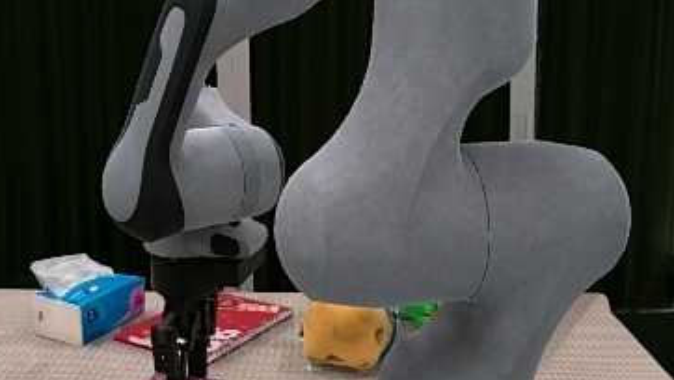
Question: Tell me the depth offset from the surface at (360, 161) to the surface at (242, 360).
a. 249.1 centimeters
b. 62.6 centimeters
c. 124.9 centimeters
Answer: b.

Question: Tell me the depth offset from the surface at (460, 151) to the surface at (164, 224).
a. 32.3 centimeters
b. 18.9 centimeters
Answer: b.

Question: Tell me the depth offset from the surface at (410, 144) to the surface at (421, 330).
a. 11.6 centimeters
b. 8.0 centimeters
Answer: a.

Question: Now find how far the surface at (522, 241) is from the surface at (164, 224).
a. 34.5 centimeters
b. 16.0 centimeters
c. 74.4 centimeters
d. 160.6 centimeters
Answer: a.

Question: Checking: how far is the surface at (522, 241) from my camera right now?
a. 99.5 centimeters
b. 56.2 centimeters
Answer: b.

